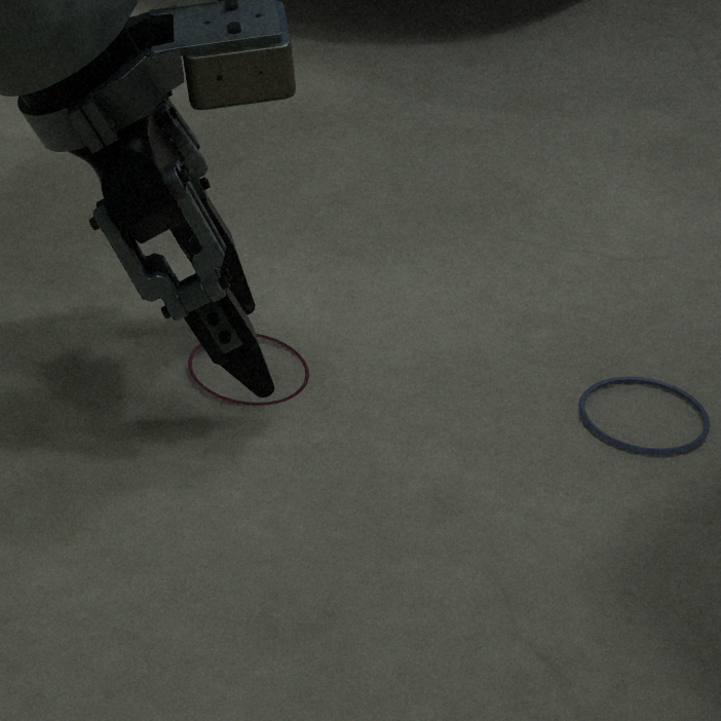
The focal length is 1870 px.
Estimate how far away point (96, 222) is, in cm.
72.5
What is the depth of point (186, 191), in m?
0.719
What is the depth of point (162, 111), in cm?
77.3
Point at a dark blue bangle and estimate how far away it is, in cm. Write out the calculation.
Pixel: (591, 390)
Edge pixels: (579, 399), (709, 431)
Size in the image = √((709 - 579)² + (431 - 399)²) = 134 px
Physical size ≈ 5.6 cm
Depth = focal length · physical size / size in the image = 1870 · 5.6 / 134 = 78.1 cm
